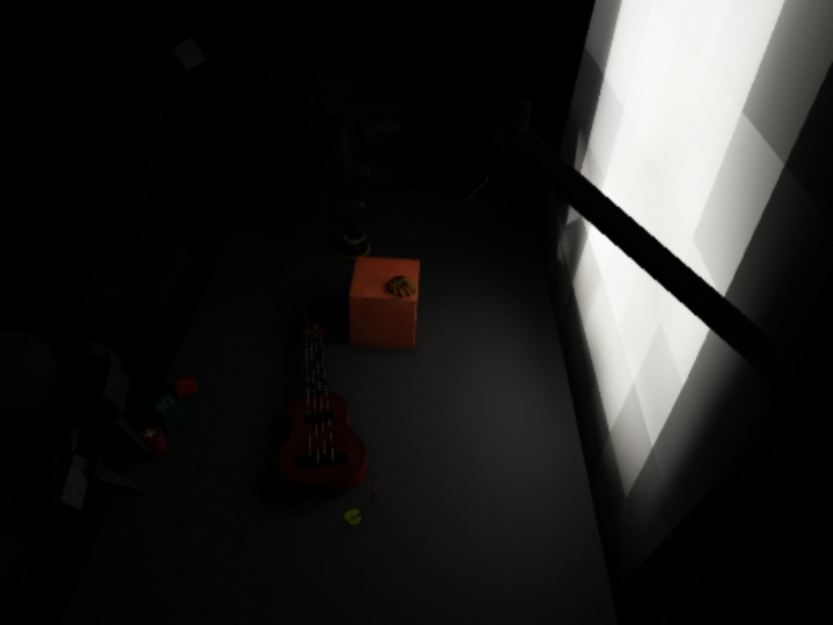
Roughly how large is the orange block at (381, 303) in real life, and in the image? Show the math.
True size ≈ 13.9 cm
Edges: (379, 347), (385, 259)
Size in pixels = √((385 − 379)² + (347 − 259)²) = 88 px
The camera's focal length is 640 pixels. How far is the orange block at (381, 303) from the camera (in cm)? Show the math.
Depth = focal length × true size ÷ size in pixels = 640 × 13.9 ÷ 88 = 101.1 cm
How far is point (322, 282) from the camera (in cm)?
112.4
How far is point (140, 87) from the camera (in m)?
0.92
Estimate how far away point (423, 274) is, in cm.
115.6
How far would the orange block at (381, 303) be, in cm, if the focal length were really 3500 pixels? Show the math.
Depth = focal length × true size ÷ size in pixels = 3500 × 13.9 ÷ 88 = 552.8 cm
